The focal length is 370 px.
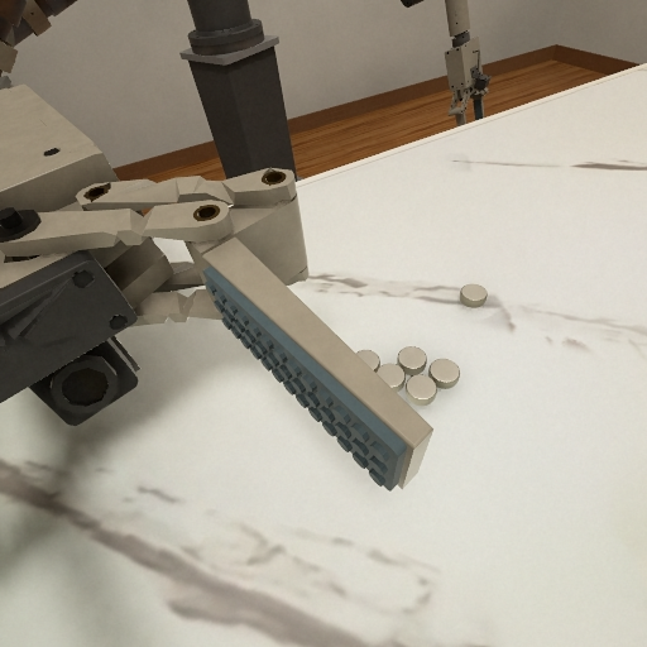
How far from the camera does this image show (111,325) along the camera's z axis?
93 millimetres

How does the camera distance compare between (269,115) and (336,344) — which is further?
(269,115)

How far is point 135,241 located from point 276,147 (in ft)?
2.62

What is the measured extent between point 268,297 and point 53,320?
52 mm

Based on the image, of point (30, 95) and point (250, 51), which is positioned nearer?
point (30, 95)

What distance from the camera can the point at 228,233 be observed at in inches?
3.20

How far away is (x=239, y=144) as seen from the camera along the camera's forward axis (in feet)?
2.47

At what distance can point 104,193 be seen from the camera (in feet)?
0.29

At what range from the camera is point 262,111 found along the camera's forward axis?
72.9 cm

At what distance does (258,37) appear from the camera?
0.65 m

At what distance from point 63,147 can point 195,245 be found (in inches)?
2.07

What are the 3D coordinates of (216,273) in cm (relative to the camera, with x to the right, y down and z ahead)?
(-2.2, -1.0, 7.7)

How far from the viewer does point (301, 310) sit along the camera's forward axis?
0.221 feet

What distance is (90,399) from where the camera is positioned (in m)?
0.11

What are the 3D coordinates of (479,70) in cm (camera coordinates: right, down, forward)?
(35.7, -58.0, 84.8)

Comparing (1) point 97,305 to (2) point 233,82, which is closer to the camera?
(1) point 97,305

